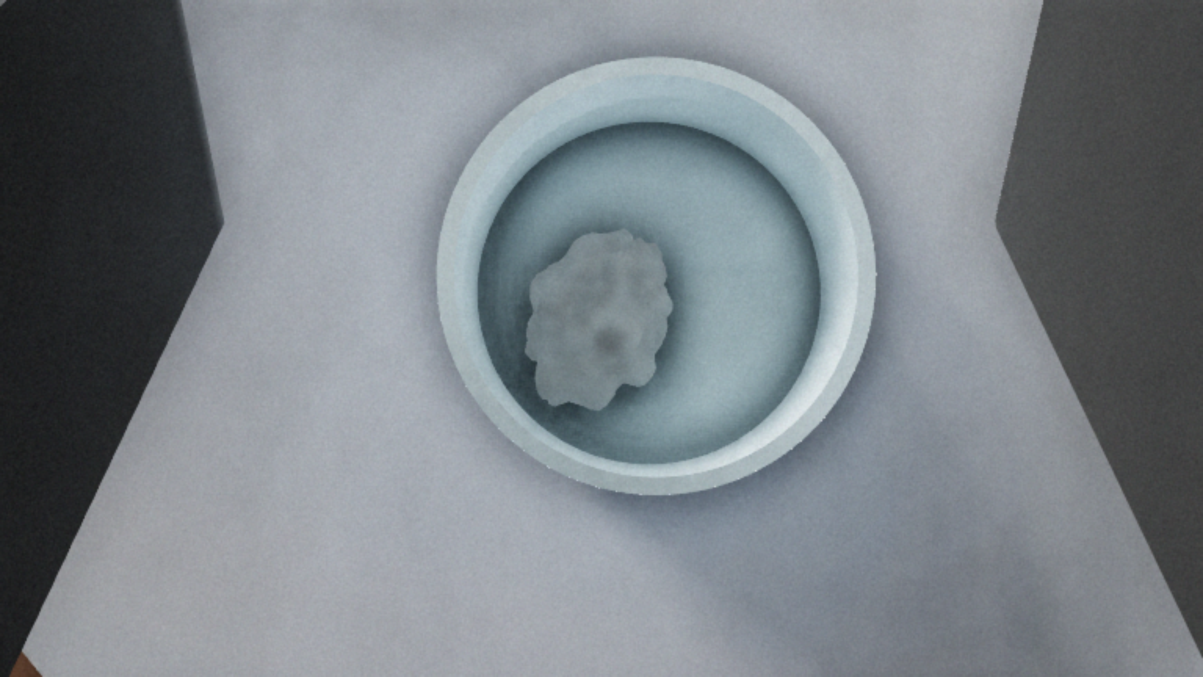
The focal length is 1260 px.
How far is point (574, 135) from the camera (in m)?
0.125
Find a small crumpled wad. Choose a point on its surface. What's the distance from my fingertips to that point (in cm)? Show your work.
Where the fingertips would meet: at (616, 56), depth: about 9.2 cm
Small crumpled wad: at (610, 323), depth: about 11.6 cm
Forward = object depth - fingertip depth = 11.6 - 9.2 = 2.4 cm
Right of the fingertips: about 0.0 cm
Down from the fingertips: about 1.9 cm
Distance = sqrt(forward^2 + right^2 + down^2) = sqrt(2.4^2 + 0.0^2 + 1.9^2) = 3.1 cm
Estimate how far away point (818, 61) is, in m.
0.129
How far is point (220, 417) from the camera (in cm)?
12.8
